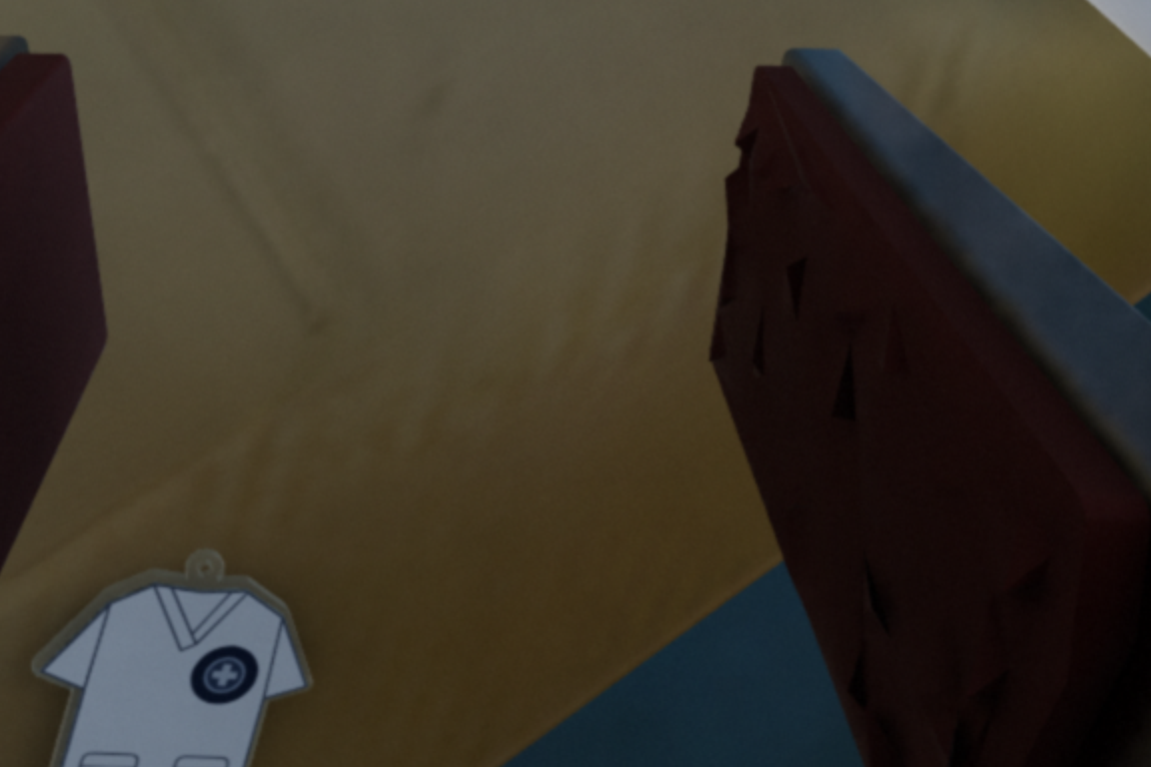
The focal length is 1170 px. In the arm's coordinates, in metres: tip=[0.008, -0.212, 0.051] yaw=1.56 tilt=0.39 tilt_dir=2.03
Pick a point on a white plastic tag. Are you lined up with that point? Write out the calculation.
White plastic tag: pixel (164, 700)
Going straight down, the gripper lands at: (165, 19)
Error right in the picture ≈ -0.007 m
Error up in the picture ≈ -0.120 m
Picture right, in the arm's axes = (cos(yaw), sin(yaw)) = (cos(1.56), sin(1.56)) = (0.011, 1.000)
Picture up, in the arm's axes = (-sin(yaw), cos(yaw)) = (-1.000, 0.011)
Move = error right * picture right + error up * picture up = -0.007 * (0.011, 1.000) + (-0.120) * (-1.000, 0.011) = (0.120, -0.008) m
Target = tip + move = (0.008, -0.212) + (0.120, -0.008) = (0.128, -0.220) m
Length of the move = sqrt(0.120^2 + (-0.008)^2) = 0.120 m
Lined up (within 0.02 m)? 0.120 >= 0.02, so no
